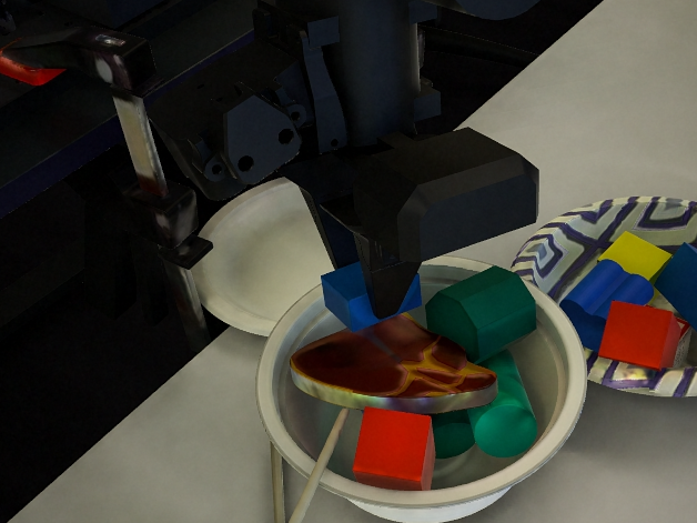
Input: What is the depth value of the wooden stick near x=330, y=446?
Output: 17.1 inches
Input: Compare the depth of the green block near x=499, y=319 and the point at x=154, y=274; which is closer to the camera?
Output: The green block near x=499, y=319
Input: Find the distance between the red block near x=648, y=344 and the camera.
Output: 18.8 inches
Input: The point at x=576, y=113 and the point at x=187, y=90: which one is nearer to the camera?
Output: The point at x=187, y=90
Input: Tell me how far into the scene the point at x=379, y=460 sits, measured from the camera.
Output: 16.6 inches
